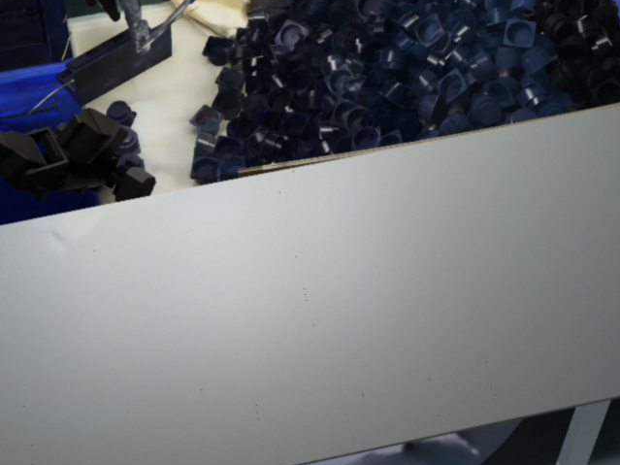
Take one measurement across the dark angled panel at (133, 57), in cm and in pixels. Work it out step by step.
Actual span ≈ 18.7 cm
Opposite edges: (67, 91), (171, 39)
Span in the image = √((171 - 67)² + (91 - 39)²) = 116 px
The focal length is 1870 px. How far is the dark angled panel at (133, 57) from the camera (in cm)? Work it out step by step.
Distance from the camera = focal length × actual span / span in the image = 1870 × 18.7 / 116 = 301.5 cm
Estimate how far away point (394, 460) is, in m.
2.526
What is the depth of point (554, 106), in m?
2.692
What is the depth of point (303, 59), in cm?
293.0
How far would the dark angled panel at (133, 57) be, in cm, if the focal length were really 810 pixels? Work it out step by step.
Distance from the camera = focal length × actual span / span in the image = 810 × 18.7 / 116 = 130.6 cm
